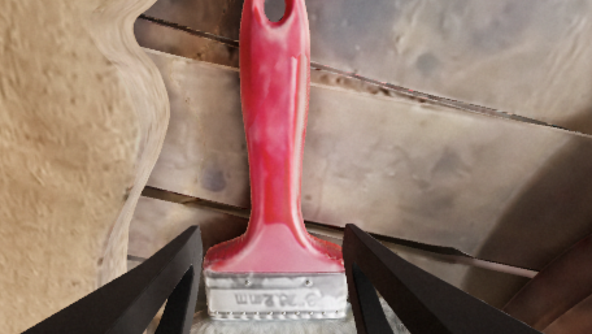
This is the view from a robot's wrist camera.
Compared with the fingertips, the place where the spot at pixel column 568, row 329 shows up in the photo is lower.
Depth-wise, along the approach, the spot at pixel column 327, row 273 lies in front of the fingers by 0.010 m.
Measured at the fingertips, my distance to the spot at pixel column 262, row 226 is 0.017 m.
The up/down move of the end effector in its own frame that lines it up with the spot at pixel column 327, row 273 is 0.032 m down.
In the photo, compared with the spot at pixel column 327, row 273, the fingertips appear higher.
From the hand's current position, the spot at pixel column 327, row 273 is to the right.
